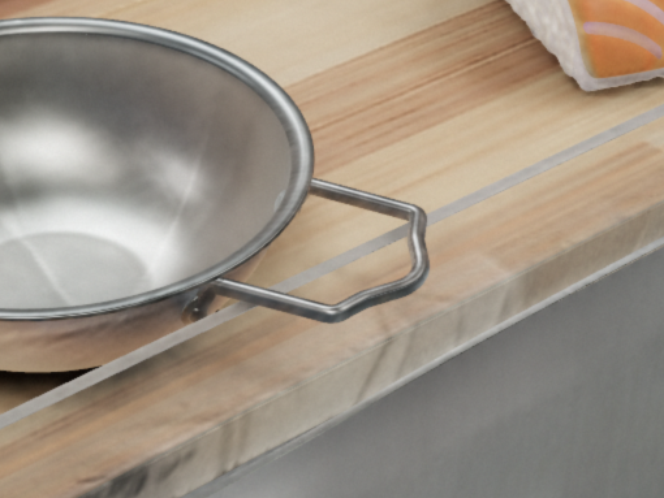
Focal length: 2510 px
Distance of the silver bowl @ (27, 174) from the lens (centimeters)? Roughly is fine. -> about 48 centimeters
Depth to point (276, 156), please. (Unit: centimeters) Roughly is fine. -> about 46 centimeters
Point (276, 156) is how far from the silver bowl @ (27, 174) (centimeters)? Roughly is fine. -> about 5 centimeters
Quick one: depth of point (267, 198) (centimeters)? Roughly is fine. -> about 46 centimeters
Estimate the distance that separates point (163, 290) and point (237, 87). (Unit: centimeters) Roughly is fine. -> about 7 centimeters
